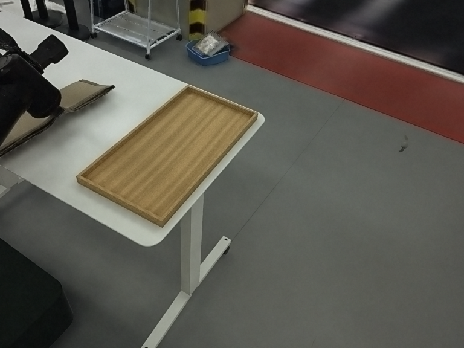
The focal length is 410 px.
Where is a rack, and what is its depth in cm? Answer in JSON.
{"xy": [148, 34], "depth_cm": 286.8}
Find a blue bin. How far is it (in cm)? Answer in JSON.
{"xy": [210, 61], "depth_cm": 298.1}
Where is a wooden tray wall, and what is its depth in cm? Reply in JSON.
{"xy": [120, 200], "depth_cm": 97.1}
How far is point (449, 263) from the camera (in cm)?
191.4
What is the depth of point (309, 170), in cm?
228.7
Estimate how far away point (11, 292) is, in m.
1.298
